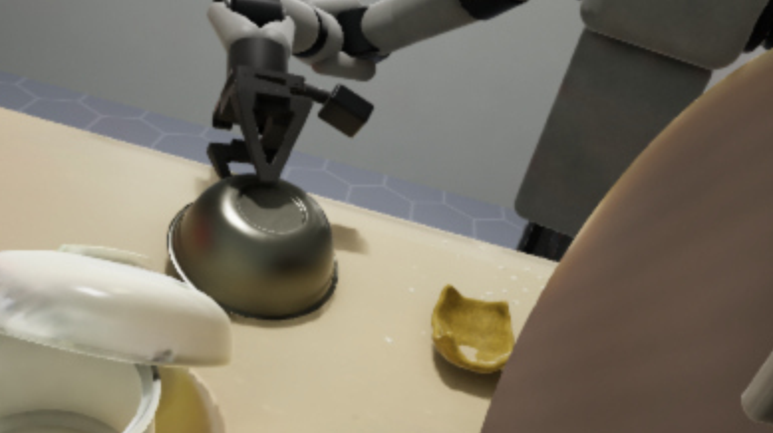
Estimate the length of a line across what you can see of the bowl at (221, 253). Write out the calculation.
Actual size: about 14.0 cm
Opposite edges: (167, 246), (333, 246)
Size in pixels = 333 - 167 = 166 px
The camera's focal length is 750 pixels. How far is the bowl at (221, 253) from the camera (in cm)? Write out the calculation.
Depth = focal length * actual size / size in pixels = 750 * 14.0 / 166 = 63.3 cm
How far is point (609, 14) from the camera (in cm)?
89.5
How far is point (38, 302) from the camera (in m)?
0.381
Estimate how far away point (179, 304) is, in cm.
41.7
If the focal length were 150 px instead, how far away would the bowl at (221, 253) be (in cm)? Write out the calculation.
Depth = focal length * actual size / size in pixels = 150 * 14.0 / 166 = 12.7 cm
